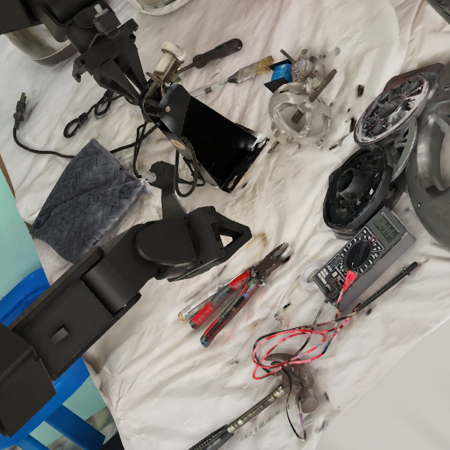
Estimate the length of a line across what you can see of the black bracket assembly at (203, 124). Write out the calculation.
Actual size: about 19.4 cm
Endpoints: (152, 73), (248, 169)
Apparent size = sqrt((248 - 152)^2 + (169 - 73)^2) = 136 px
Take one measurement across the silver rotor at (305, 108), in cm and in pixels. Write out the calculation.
Actual size: about 8.3 cm
Endpoints: (268, 111), (330, 107)
Apparent size = sqrt((330 - 268)^2 + (111 - 107)^2) = 62 px
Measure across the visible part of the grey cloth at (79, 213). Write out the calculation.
Actual size: about 15.8 cm
Endpoints: (52, 248), (120, 164)
Apparent size = sqrt((120 - 52)^2 + (248 - 164)^2) = 108 px
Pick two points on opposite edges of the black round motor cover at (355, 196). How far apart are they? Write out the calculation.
Actual size: about 11.8 cm
Endpoints: (325, 223), (393, 163)
Apparent size = sqrt((393 - 325)^2 + (223 - 163)^2) = 91 px
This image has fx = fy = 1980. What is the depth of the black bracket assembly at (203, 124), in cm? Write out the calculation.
Depth = focal length * actual size / apparent size = 1980 * 19.4 / 136 = 282.4 cm
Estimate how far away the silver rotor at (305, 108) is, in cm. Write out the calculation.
Depth = focal length * actual size / apparent size = 1980 * 8.3 / 62 = 265.1 cm
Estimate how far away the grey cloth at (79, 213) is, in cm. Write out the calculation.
Depth = focal length * actual size / apparent size = 1980 * 15.8 / 108 = 289.7 cm
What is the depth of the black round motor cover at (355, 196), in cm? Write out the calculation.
Depth = focal length * actual size / apparent size = 1980 * 11.8 / 91 = 256.7 cm
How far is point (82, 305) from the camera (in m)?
2.26
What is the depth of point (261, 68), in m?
2.79
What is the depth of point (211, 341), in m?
2.53
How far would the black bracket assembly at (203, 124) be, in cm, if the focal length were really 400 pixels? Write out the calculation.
Depth = focal length * actual size / apparent size = 400 * 19.4 / 136 = 57.1 cm
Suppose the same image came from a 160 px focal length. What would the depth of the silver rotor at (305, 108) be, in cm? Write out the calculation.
Depth = focal length * actual size / apparent size = 160 * 8.3 / 62 = 21.4 cm
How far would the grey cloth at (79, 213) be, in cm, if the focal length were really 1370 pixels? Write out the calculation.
Depth = focal length * actual size / apparent size = 1370 * 15.8 / 108 = 200.4 cm
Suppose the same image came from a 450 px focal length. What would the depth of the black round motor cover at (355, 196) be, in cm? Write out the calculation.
Depth = focal length * actual size / apparent size = 450 * 11.8 / 91 = 58.4 cm
